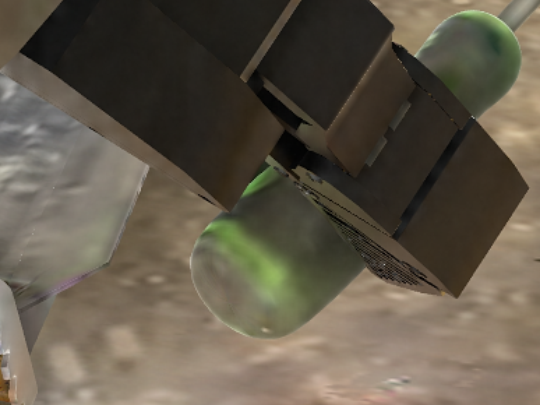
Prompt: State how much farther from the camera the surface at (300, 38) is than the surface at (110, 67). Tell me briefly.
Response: 4.0 centimeters, approximately.

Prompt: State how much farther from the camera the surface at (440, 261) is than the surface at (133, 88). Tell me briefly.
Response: 10.7 centimeters, approximately.

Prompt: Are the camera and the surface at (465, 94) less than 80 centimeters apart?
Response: yep

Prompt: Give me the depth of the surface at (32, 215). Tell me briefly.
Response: Estimated at 42.0 centimeters.

